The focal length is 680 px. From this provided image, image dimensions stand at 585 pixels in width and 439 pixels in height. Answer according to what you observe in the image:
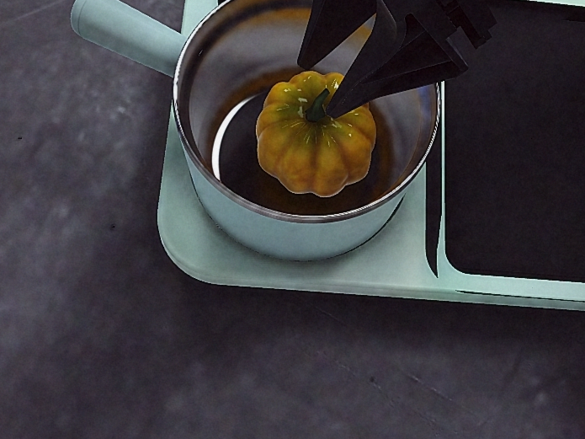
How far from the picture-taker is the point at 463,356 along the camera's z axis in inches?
19.51

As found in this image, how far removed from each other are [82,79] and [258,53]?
0.541 feet

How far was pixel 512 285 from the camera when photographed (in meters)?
0.458

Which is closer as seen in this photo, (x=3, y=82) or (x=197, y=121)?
(x=197, y=121)

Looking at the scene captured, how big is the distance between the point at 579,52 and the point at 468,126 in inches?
4.68

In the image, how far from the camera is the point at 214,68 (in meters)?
0.451

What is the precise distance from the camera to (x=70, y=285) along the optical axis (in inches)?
19.68

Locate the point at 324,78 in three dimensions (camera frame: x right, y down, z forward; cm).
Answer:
(2.1, -9.2, 44.9)

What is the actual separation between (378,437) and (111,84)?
0.344 m

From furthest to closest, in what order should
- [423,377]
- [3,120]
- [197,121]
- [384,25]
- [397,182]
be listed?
[3,120], [423,377], [197,121], [397,182], [384,25]

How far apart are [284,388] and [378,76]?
238 millimetres

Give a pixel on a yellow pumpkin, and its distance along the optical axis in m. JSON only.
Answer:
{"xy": [330, 148], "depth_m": 0.426}

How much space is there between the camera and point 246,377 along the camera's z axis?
1.584 feet

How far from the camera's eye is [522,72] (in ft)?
1.730

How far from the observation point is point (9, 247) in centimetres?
50.7

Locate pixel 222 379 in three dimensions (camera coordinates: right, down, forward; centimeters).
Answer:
(-5.0, 11.5, 48.2)

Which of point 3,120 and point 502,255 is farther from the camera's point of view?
point 3,120

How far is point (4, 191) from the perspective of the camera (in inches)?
20.54
